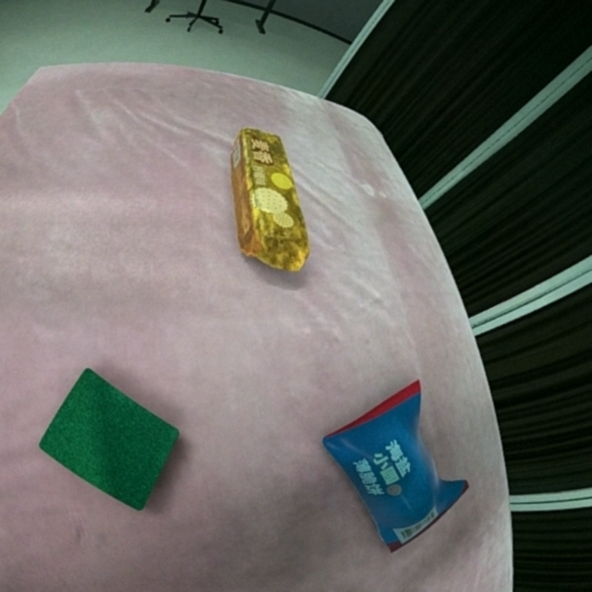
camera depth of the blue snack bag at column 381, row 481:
20 cm
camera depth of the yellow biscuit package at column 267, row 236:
25 cm
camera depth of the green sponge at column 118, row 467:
14 cm
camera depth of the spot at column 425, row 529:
20 cm
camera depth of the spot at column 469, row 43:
49 cm
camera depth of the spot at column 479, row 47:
49 cm
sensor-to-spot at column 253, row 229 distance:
25 cm
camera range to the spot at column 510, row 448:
61 cm
